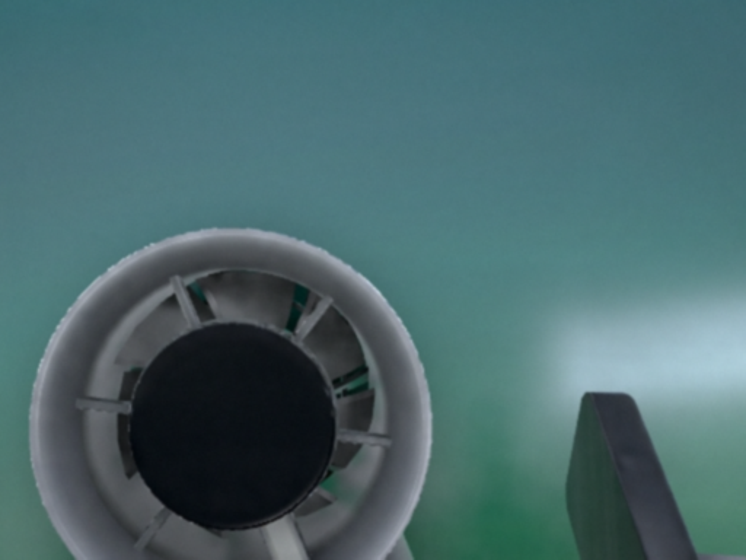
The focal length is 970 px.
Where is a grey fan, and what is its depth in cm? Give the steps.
Location: (188, 460)
Edges: (32, 393), (428, 393)
Size in pixels = 428 - 32 = 396 px
True size ~ 5.7 cm
Depth = focal length * true size / size in pixels = 970 * 5.7 / 396 = 14.0 cm
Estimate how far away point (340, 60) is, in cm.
20.8
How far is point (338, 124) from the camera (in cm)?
20.6
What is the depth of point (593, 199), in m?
0.200
